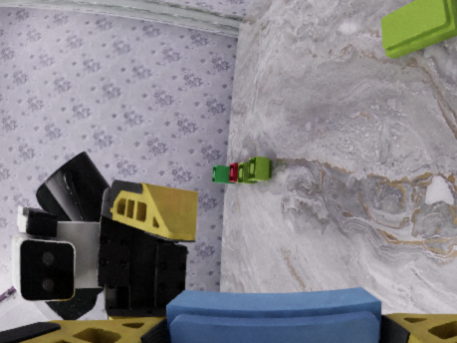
From the tips of the fingers, how far forward along the approach axis is the long lime green toy brick at pixel (423, 19)?
A: 0.027 metres
B: 0.048 metres
C: 0.084 metres
D: 0.148 metres
C

How far to the left or right of where the gripper is pointing is the long lime green toy brick at pixel (423, 19)?
A: 0.096 metres to the left
B: 0.096 metres to the right
B

